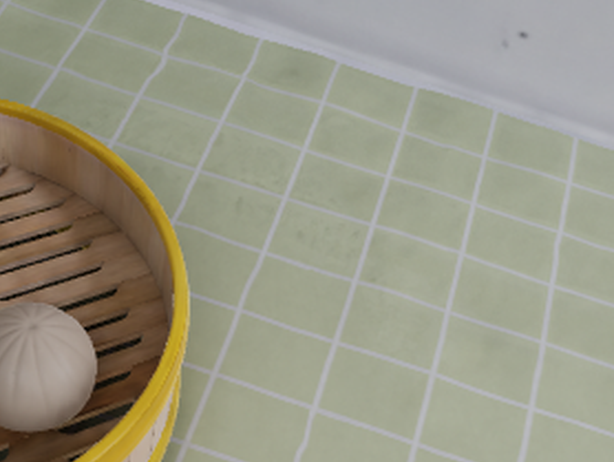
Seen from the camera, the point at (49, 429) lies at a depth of 17in.
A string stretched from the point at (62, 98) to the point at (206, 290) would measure 6in.
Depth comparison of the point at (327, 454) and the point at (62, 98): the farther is the point at (62, 98).
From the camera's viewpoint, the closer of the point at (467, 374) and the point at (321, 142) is the point at (467, 374).
